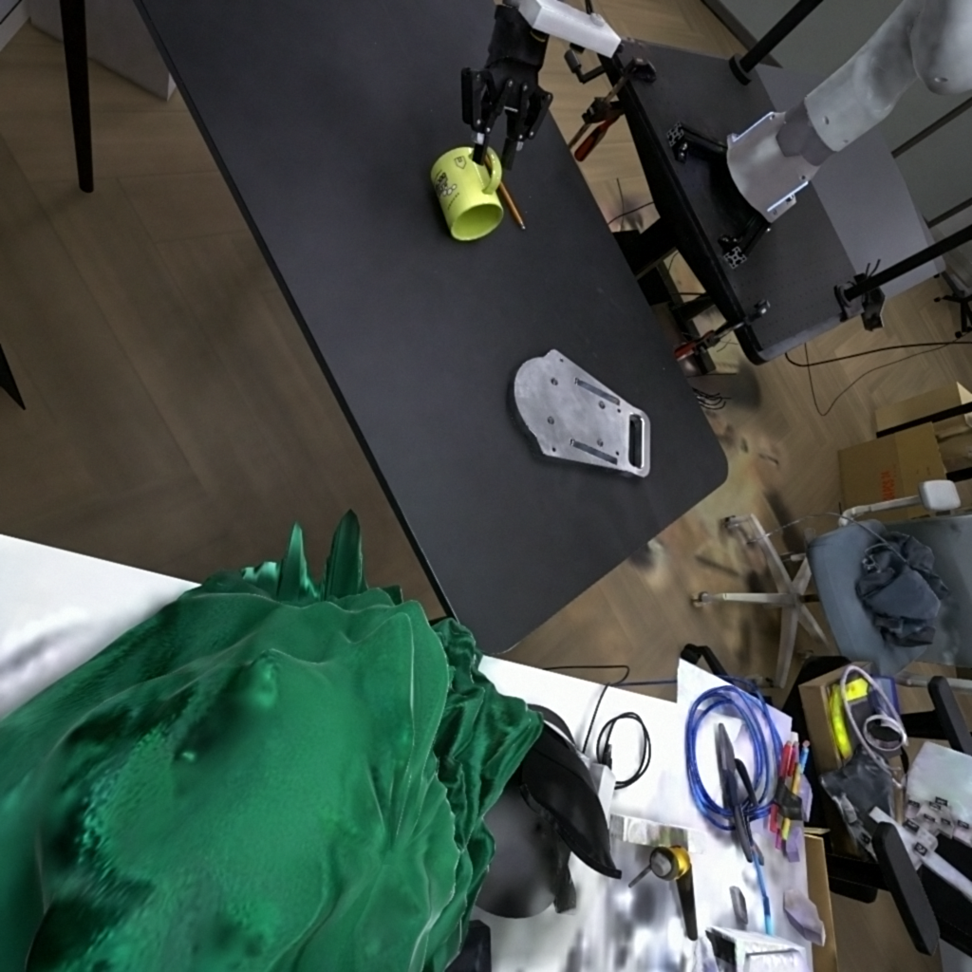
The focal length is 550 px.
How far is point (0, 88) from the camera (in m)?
1.282
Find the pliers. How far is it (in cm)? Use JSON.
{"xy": [727, 765], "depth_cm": 87.5}
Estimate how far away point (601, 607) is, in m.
1.820
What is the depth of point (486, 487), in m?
0.766
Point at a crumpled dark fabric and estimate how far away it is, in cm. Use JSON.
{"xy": [899, 573], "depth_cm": 175.7}
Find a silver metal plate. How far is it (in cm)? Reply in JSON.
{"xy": [561, 403], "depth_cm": 85.9}
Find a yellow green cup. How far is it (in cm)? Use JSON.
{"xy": [462, 184], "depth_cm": 79.9}
